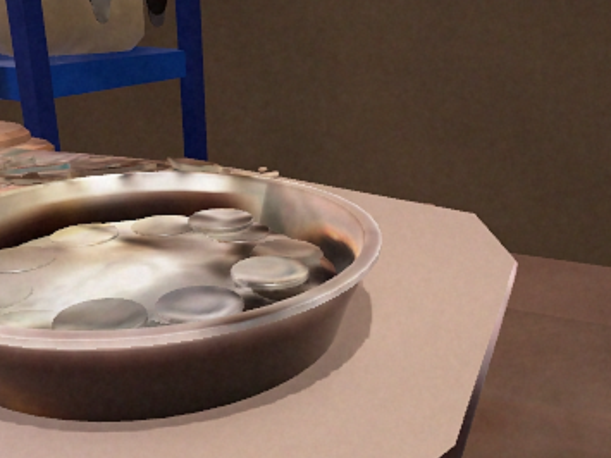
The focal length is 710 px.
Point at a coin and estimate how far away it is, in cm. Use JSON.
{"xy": [214, 224], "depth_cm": 26.1}
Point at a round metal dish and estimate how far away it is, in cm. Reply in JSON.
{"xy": [126, 372], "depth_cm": 16.5}
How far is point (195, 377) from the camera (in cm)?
17.2
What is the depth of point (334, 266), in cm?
24.4
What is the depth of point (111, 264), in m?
0.233
